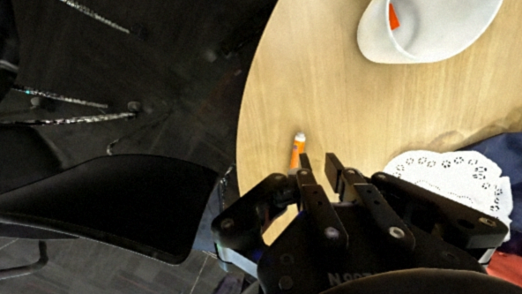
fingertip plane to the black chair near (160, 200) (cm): 15
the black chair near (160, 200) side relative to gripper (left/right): left
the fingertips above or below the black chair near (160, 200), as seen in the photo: above
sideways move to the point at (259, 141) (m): left by 0.07
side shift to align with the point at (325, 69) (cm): right by 3
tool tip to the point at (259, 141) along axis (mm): 112
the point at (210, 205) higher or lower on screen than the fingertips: lower
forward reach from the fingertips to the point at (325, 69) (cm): 11
